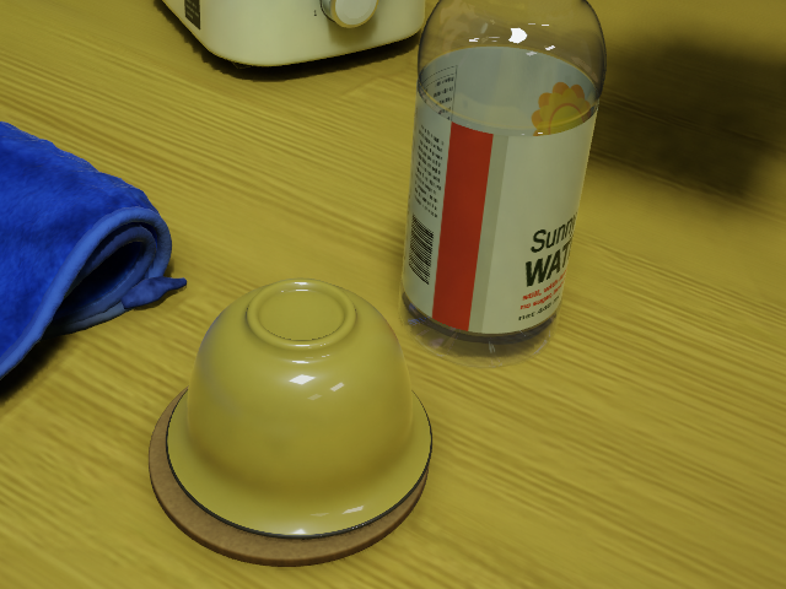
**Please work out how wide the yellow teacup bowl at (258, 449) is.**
85 mm

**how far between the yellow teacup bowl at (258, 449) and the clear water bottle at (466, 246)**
103 mm

